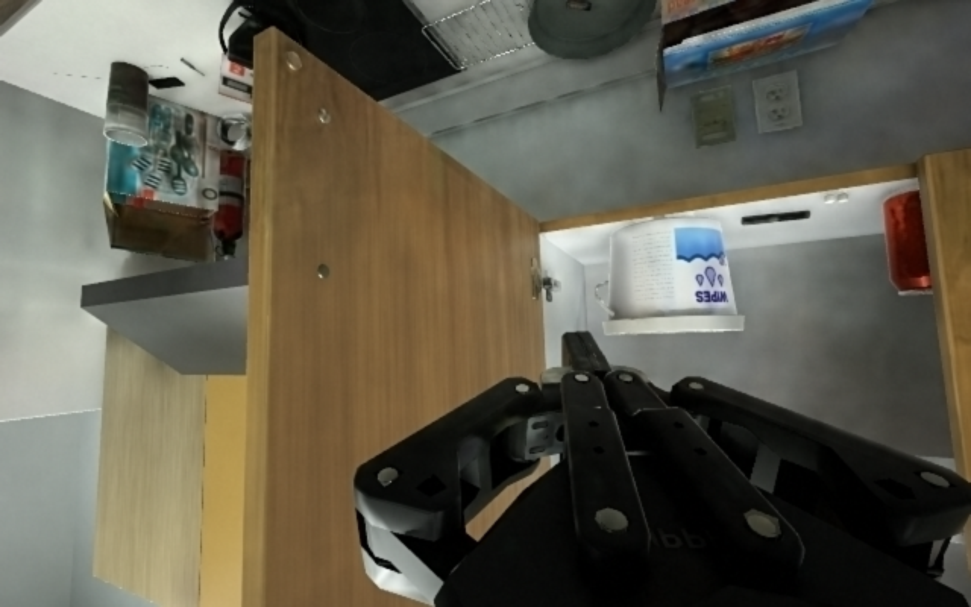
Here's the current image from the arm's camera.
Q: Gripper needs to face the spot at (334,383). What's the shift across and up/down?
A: I'd say 134 mm to the left and 56 mm down.
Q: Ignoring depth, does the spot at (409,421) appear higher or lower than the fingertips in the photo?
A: In the photo, the spot at (409,421) appears lower than the fingertips.
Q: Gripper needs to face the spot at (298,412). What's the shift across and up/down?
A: I'd say 145 mm to the left and 59 mm down.
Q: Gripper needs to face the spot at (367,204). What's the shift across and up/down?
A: I'd say 127 mm to the left and 46 mm up.
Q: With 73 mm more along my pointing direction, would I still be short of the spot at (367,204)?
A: yes
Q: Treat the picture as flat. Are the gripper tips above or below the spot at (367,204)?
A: The gripper tips appear below the spot at (367,204) in the picture.
